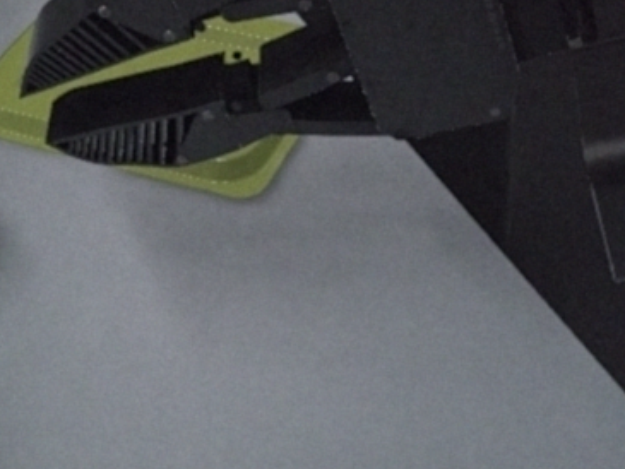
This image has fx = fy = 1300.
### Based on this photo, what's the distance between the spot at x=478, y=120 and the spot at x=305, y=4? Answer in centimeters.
6.7 cm

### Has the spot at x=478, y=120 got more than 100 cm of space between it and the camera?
no

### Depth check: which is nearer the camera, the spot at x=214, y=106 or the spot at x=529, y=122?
the spot at x=214, y=106

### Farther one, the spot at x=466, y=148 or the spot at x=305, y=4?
the spot at x=466, y=148

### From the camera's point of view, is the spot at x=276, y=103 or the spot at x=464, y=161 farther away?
the spot at x=464, y=161

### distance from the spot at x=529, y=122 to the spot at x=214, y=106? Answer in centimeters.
73.6 cm

